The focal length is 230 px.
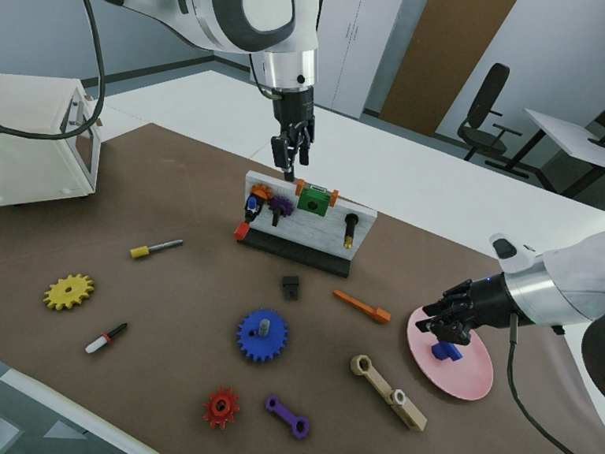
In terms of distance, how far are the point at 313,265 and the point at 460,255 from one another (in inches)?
21.15

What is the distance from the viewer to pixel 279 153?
42.2 centimetres

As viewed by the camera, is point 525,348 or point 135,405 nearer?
point 135,405

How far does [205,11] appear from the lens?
0.262m

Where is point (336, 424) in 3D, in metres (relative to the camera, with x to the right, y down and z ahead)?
(0.062, 0.359, 0.423)

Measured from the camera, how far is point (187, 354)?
451 millimetres

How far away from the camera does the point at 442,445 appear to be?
432mm

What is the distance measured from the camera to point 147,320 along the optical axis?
0.477 meters

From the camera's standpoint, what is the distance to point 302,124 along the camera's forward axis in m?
0.453

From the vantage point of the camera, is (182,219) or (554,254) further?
(182,219)

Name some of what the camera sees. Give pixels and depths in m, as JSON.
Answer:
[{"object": "wedge", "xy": [379, 312], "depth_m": 0.562}, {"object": "blue t-shaped knob", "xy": [442, 349], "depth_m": 0.522}, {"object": "board", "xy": [302, 236], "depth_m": 0.644}, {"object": "pin", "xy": [121, 327], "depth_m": 0.450}, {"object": "blue gear wheel", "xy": [274, 336], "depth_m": 0.481}, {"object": "yellow gear", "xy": [76, 286], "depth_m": 0.481}]

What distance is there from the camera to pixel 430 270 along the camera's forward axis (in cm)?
72.4

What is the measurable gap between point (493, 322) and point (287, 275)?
42.1cm

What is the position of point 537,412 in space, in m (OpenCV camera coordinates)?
(0.510, 0.403, 0.504)

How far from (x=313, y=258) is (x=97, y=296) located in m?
0.489

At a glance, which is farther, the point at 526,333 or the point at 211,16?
the point at 526,333

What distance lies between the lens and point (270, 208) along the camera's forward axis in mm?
583

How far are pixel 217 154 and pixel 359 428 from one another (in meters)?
0.933
